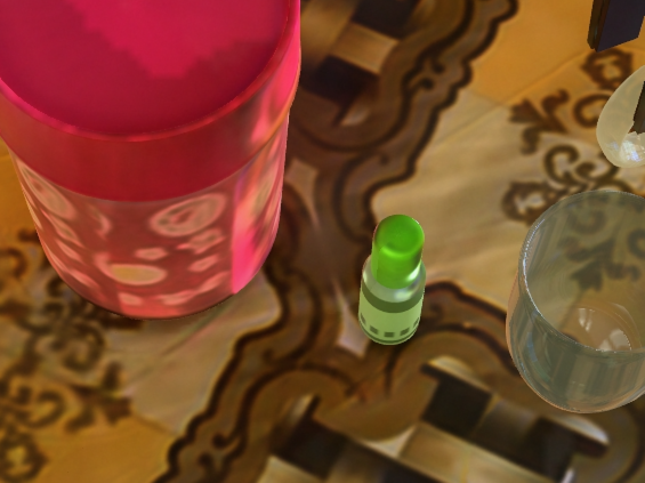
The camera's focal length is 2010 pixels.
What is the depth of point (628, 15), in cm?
84.2
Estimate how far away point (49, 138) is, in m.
0.751
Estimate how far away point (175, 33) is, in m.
0.765
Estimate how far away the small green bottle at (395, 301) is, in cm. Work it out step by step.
Physical size ≈ 2.8 cm
Opposite edges: (359, 297), (422, 304)
Size in pixels = sqrt((422 - 359)^2 + (304 - 297)^2) = 63 px
Depth = focal length * physical size / size in pixels = 2010 * 2.8 / 63 = 89.3 cm
